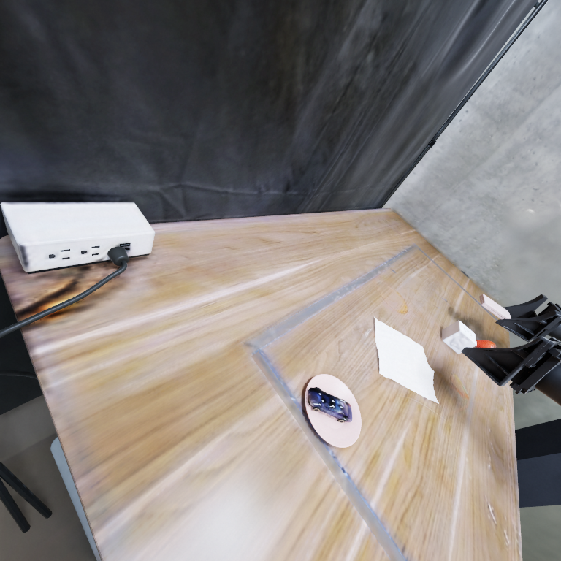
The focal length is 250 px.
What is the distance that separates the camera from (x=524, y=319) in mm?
663

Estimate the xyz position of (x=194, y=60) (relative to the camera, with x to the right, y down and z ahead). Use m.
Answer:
(-0.096, -0.245, 0.280)

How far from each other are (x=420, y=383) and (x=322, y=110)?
1.880 ft

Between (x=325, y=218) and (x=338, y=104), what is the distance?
355 mm

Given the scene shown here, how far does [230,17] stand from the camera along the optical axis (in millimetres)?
268

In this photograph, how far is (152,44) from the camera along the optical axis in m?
0.247

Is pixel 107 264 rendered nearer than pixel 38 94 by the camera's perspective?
No

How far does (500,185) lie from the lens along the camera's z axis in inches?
42.17

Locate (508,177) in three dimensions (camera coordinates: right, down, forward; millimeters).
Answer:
(956, -431, 1052)

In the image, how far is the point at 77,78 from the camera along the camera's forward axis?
0.235 m

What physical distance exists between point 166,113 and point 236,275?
248 mm

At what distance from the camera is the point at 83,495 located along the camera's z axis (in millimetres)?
202

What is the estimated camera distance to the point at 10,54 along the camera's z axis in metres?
0.201

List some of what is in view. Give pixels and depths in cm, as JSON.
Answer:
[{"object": "white cloth", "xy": [418, 378], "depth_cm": 50.9}, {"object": "white box", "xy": [36, 237], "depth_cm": 26.8}, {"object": "white block", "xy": [464, 334], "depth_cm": 63.4}, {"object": "pink disc", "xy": [327, 383], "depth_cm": 38.5}]

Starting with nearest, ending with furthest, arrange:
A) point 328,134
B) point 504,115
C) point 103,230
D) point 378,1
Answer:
1. point 103,230
2. point 378,1
3. point 328,134
4. point 504,115

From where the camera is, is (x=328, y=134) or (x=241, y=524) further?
(x=328, y=134)

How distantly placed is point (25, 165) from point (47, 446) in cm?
96.5

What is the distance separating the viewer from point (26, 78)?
0.216m
